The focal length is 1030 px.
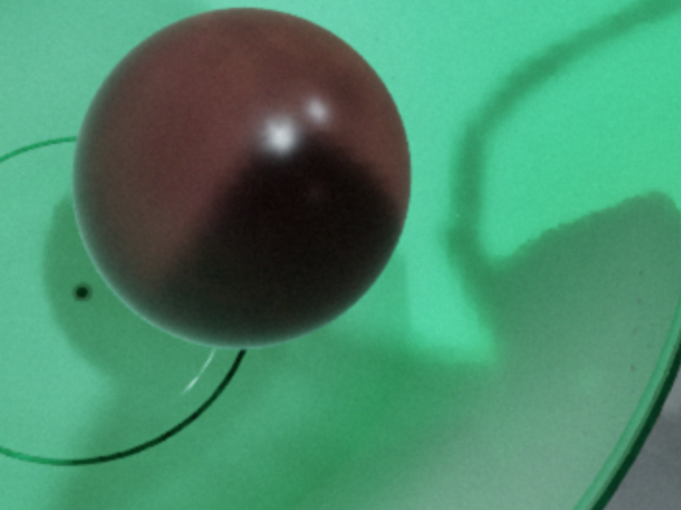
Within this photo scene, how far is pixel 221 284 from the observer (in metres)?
0.142

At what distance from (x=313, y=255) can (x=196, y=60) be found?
31mm

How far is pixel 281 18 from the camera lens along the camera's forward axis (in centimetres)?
15.2

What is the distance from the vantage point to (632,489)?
179 millimetres

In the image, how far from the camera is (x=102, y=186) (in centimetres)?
14.5

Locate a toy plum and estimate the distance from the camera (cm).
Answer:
(254, 158), 13.7 cm

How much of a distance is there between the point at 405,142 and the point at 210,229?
0.035 meters

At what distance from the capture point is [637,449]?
0.094 metres

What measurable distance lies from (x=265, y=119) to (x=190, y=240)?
19 mm

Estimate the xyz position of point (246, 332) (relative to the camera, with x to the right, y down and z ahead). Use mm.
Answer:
(-14, 11, 149)

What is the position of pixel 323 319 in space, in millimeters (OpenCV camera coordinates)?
(-3, 10, 153)

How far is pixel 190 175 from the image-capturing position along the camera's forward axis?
0.138m

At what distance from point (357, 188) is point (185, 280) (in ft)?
0.089

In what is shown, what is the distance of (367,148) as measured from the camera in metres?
0.144

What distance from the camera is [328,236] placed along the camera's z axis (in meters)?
0.142
